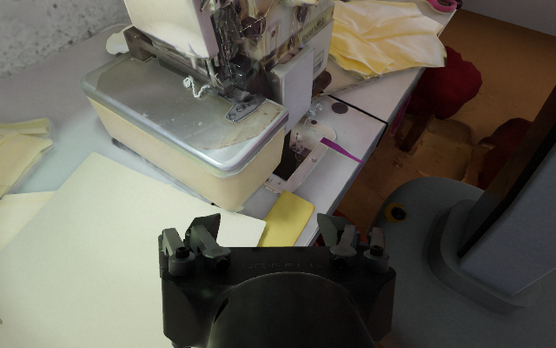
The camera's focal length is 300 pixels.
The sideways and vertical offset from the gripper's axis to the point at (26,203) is 10.5 inches to the left and 0.6 inches down.
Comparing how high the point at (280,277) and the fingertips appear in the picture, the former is lower.
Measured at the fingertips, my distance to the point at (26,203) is 11.5 inches.
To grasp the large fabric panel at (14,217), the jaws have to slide left.
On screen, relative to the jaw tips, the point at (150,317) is lower.
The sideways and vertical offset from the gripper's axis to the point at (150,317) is 4.2 inches to the left and 3.9 inches down.
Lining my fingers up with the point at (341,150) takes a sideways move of 4.2 inches to the right.
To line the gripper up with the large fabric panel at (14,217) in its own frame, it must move 1.1 inches down.
